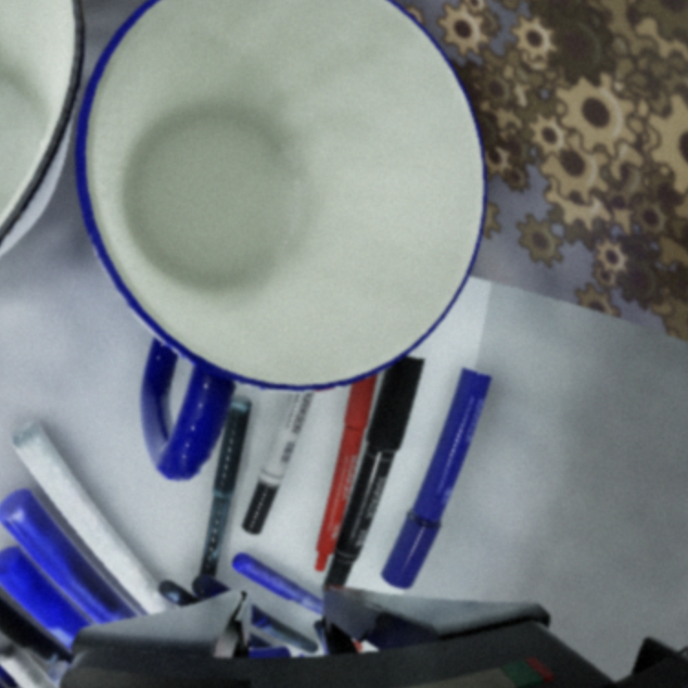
Depth to the thick blue marker at (399, 573), please. I need it in millimeters.
I'd estimate 238 mm.
Let me check the distance from the mug at (260, 86) to the thick blue marker at (399, 573). I need it in millimeters.
That's roughly 255 mm.
Give me the depth of the spot at pixel (621, 185). I need it in millimeters.
83 mm from the camera.
Find the real distance, not the image one, between the spot at pixel (207, 571) and the spot at pixel (397, 99). I need it in millimeters.
Approximately 205 mm.
In this picture, how far from the camera is the mug at (260, 86) in millimeters?
It's about 126 mm away.
